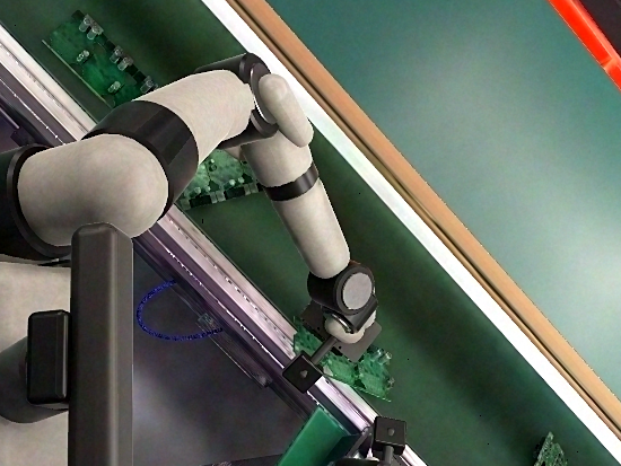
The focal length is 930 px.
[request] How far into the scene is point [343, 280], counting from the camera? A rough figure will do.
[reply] roughly 109 cm
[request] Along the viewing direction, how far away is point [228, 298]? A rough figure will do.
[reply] roughly 136 cm
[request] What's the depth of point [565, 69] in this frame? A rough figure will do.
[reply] roughly 126 cm
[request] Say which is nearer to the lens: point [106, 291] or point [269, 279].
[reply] point [106, 291]
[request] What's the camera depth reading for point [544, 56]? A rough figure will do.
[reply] roughly 124 cm
